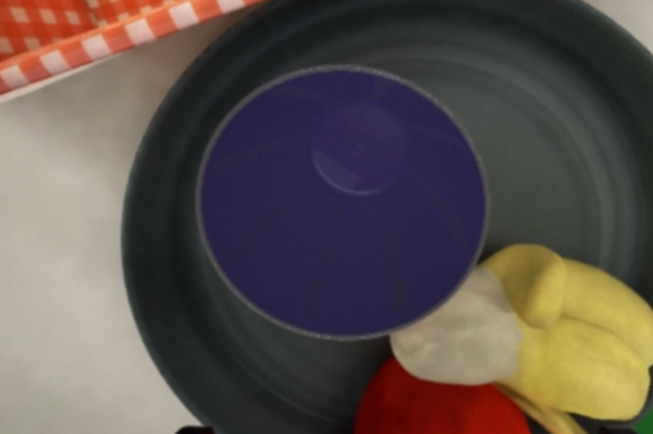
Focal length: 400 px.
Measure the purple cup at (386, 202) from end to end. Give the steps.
Real size ≈ 8.0 cm
Edge pixels: (195, 202), (490, 202)
Size in pixels = 490 − 195 = 295 px
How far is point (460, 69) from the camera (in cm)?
17.6
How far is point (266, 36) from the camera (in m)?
0.15
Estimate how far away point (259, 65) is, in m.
0.17
